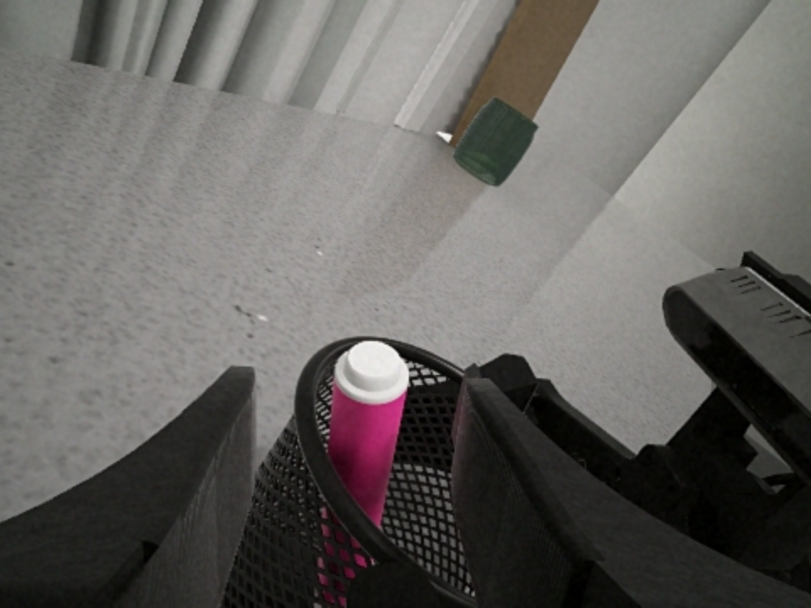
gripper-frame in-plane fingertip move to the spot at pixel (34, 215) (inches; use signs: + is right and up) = (-6.7, -0.8)
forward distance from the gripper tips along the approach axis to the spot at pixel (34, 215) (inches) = 8.3
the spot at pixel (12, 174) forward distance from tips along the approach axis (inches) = 9.4
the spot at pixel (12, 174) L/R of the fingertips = left
